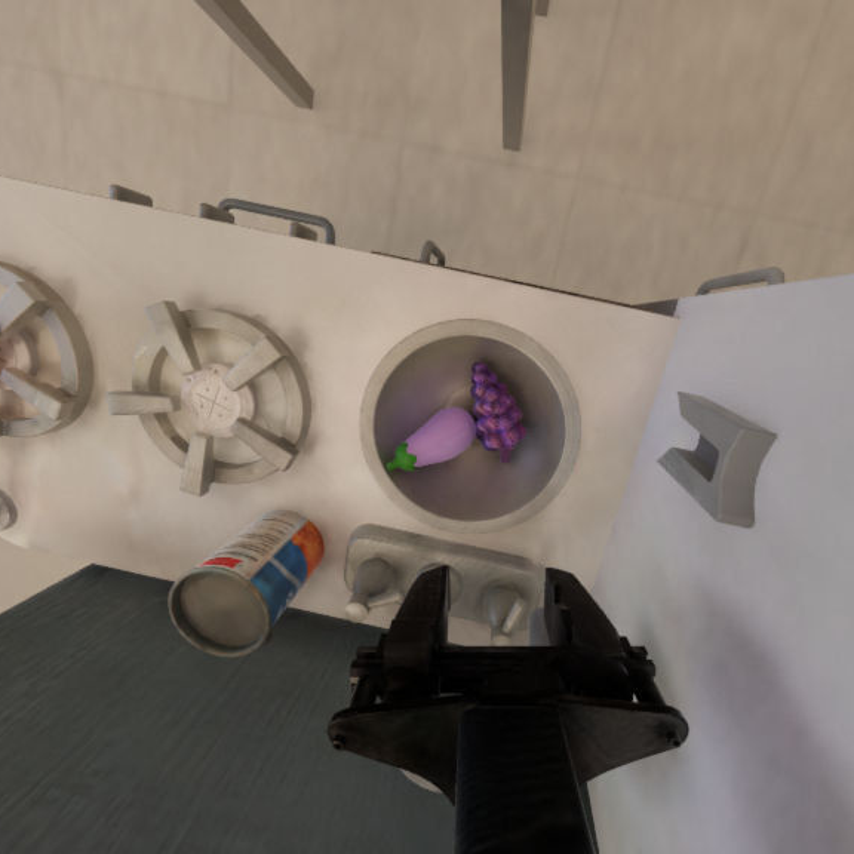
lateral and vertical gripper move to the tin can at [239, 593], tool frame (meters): 0.159 left, 0.049 down
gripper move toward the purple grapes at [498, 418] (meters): 0.008 right, 0.050 up, 0.142 forward
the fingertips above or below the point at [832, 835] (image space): above
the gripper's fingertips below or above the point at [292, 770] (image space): above
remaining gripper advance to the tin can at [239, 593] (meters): 0.068
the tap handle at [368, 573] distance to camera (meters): 0.288
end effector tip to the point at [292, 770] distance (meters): 0.233
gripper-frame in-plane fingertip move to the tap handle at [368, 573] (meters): 0.087 left, 0.056 down
